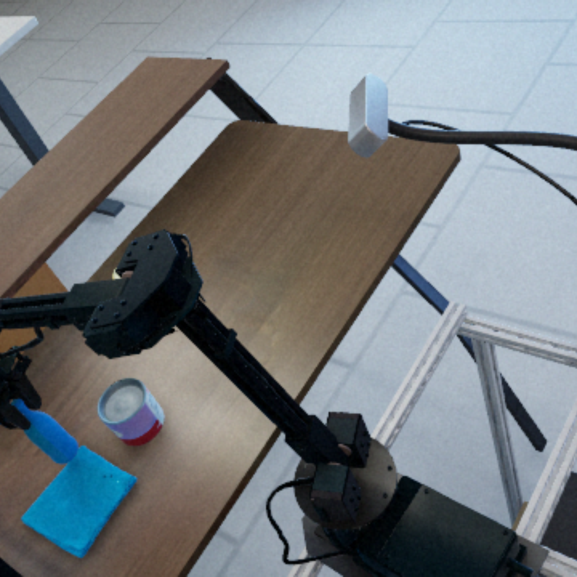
[request] Would the can make it through a 3 cm-wide passage?
[reply] No.
